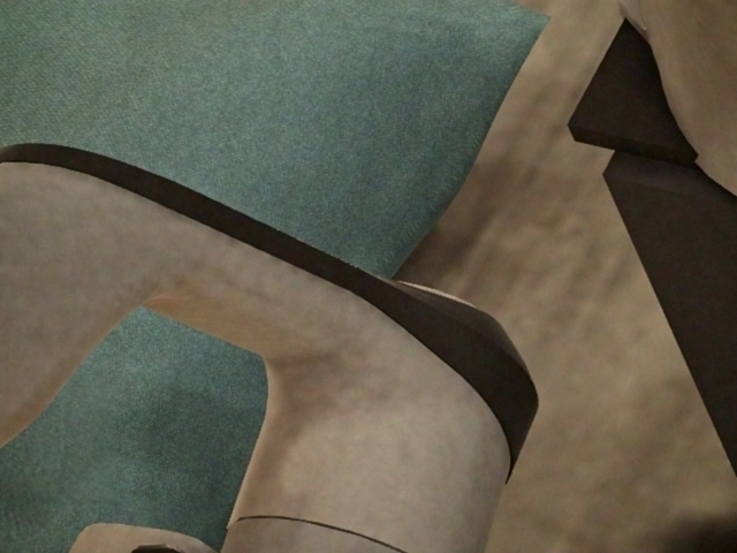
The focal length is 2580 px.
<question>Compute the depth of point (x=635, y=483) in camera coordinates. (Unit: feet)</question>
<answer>Estimated at 4.2 feet.</answer>
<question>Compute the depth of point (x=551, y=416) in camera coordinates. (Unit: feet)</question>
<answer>Estimated at 4.3 feet.</answer>
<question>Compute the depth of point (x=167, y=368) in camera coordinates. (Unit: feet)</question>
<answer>Estimated at 4.1 feet.</answer>
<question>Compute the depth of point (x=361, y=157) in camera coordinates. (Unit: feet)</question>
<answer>Estimated at 4.3 feet.</answer>
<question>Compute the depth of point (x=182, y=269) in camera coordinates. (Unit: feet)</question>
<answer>Estimated at 2.9 feet.</answer>
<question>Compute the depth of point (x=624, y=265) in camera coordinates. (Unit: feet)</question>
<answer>Estimated at 4.4 feet.</answer>
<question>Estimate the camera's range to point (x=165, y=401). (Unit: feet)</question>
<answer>I'd estimate 4.1 feet.</answer>
